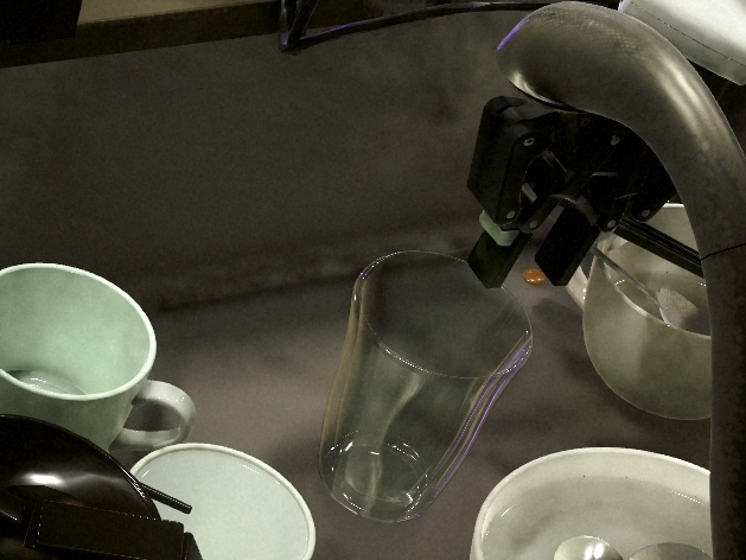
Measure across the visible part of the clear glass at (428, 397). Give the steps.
Actual size ≈ 7.7 cm
Endpoints: (343, 345), (480, 430)
Apparent size = sqrt((480 - 343)^2 + (430 - 345)^2) = 161 px
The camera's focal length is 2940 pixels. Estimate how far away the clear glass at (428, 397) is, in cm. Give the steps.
Depth = focal length * actual size / apparent size = 2940 * 7.7 / 161 = 140.6 cm
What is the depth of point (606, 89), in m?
1.107
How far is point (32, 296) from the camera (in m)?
1.394
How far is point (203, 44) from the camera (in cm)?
141.8
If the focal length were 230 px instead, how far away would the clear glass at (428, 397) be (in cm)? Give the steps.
Depth = focal length * actual size / apparent size = 230 * 7.7 / 161 = 11.0 cm
